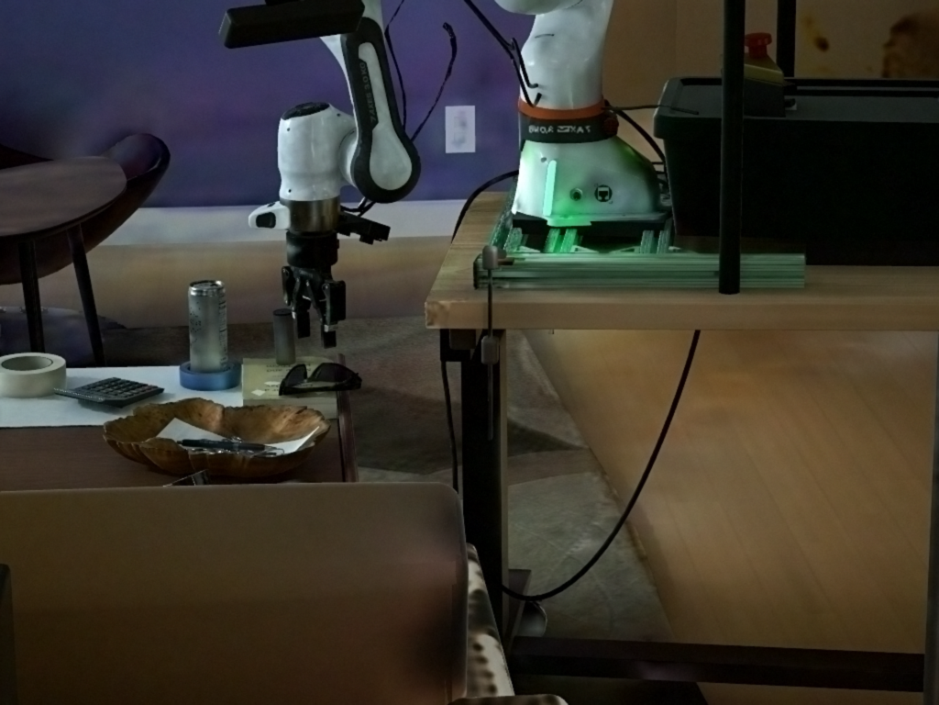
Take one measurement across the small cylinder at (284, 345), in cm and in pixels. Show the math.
True span ~ 8.6 cm
Opposite edges: (282, 308), (286, 365)
Span in the image = sqrt((286 - 282)**2 + (365 - 308)**2) = 57 px
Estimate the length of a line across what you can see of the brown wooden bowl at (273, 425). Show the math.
True span ~ 30.8 cm
Opposite edges: (105, 430), (319, 443)
Span in the image = sqrt((319 - 105)**2 + (443 - 430)**2) = 214 px
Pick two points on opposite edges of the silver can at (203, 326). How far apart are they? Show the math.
True span ~ 5.6 cm
Opposite edges: (189, 327), (226, 326)
Span in the image = sqrt((226 - 189)**2 + (327 - 326)**2) = 37 px
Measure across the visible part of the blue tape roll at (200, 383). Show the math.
True span ~ 9.4 cm
Opposite edges: (179, 377), (241, 374)
Span in the image = sqrt((241 - 179)**2 + (377 - 374)**2) = 62 px
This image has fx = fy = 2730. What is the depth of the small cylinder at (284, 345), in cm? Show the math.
Depth = focal length * true span / span in the image = 2730 * 8.6 / 57 = 411.9 cm
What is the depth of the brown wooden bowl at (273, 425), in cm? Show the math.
Depth = focal length * true span / span in the image = 2730 * 30.8 / 214 = 392.9 cm
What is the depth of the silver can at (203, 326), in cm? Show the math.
Depth = focal length * true span / span in the image = 2730 * 5.6 / 37 = 413.2 cm
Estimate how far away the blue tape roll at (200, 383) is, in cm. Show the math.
Depth = focal length * true span / span in the image = 2730 * 9.4 / 62 = 413.9 cm
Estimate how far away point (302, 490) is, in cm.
239.7
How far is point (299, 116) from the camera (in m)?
3.888
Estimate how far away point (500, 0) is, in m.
3.570
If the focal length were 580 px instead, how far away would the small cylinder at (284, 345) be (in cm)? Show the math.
Depth = focal length * true span / span in the image = 580 * 8.6 / 57 = 87.5 cm
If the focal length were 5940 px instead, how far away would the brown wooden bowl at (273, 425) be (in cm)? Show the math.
Depth = focal length * true span / span in the image = 5940 * 30.8 / 214 = 854.9 cm
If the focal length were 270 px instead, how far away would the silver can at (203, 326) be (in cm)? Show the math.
Depth = focal length * true span / span in the image = 270 * 5.6 / 37 = 40.9 cm
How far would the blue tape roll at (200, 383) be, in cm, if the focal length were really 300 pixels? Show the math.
Depth = focal length * true span / span in the image = 300 * 9.4 / 62 = 45.5 cm
